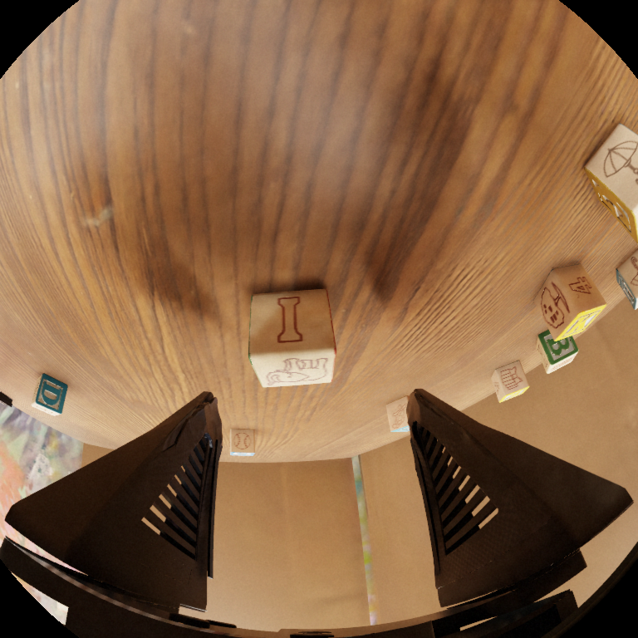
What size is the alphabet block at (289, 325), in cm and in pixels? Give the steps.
Physical size: about 3.9 cm
Edge pixels: (287, 291), (294, 385)
Apparent size = sqrt((294 - 287)^2 + (385 - 291)^2) = 94 px
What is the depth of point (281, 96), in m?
0.050
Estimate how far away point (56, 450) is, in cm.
49.0
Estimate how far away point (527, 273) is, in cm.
11.4
